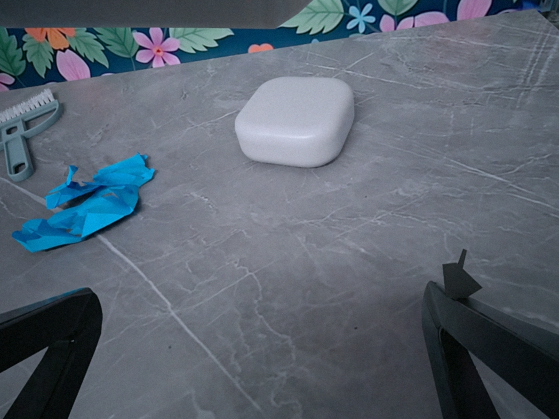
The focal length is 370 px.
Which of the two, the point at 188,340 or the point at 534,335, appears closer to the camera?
the point at 534,335

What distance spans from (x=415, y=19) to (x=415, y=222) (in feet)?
1.053

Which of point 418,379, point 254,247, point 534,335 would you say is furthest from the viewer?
point 254,247

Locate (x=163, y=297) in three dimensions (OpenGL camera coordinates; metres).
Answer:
(-0.069, -0.052, -0.222)

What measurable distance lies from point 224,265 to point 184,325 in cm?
4.2

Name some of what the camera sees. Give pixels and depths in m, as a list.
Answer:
- blue paper scrap (50, 231): 0.267 m
- grey brush (12, 155): 0.359 m

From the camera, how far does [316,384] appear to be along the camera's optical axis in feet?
0.569

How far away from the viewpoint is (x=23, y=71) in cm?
50.6

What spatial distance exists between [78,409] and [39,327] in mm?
134

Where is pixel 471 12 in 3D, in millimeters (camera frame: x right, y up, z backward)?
(223, 229, -423)

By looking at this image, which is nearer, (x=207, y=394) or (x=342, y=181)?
(x=207, y=394)

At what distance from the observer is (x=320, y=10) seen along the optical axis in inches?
17.00

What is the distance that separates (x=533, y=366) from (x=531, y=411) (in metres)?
0.124

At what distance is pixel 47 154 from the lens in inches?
14.11

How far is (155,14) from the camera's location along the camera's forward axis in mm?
21

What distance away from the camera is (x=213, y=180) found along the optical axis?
288 mm

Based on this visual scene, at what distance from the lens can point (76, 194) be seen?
0.283m

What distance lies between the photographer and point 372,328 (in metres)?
0.186
